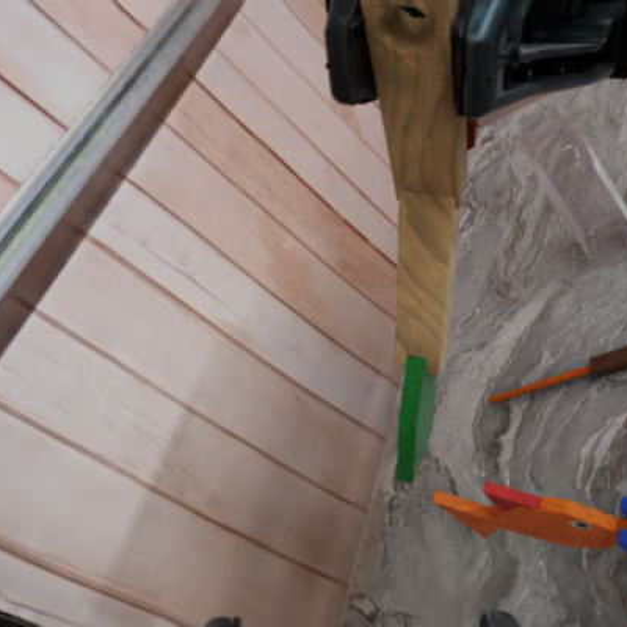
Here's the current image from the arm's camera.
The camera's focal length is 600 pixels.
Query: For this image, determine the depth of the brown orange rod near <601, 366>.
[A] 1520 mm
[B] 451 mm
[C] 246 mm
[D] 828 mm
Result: B
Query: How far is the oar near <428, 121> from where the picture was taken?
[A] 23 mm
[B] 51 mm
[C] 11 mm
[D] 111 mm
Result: D
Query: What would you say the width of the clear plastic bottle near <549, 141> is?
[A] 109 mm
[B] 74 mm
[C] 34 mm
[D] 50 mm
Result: D
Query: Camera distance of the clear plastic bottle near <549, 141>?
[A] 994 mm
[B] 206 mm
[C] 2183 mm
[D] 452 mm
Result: D
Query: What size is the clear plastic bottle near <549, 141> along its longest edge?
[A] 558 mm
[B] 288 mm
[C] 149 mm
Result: C
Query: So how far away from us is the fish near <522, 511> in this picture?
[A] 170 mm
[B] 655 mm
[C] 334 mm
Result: C
